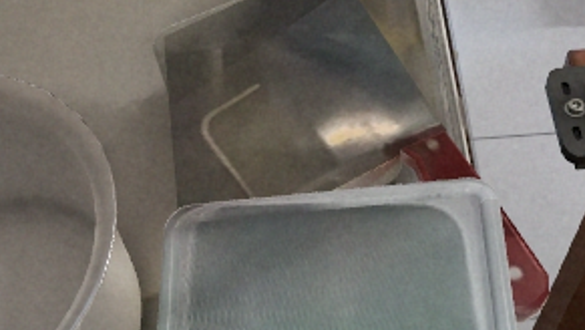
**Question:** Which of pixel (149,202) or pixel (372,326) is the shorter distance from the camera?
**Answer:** Pixel (372,326)

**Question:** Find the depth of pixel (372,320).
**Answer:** Around 394 millimeters

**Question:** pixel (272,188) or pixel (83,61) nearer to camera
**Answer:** Pixel (272,188)

